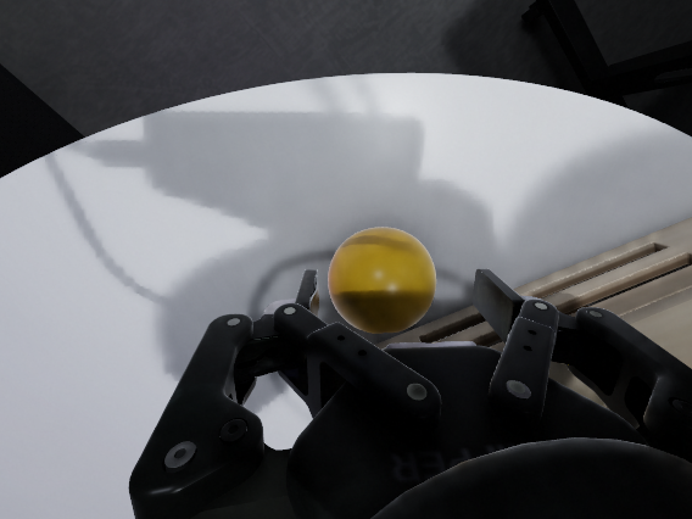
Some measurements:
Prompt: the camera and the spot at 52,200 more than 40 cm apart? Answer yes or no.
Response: no

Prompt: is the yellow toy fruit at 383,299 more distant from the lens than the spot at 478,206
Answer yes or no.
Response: no

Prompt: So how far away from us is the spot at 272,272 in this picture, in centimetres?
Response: 19.3 cm

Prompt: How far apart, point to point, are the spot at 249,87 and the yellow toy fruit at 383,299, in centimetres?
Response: 86.4 cm

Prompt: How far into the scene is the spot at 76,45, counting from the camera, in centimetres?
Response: 74.4 cm

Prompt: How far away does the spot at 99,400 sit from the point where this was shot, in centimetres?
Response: 22.3 cm

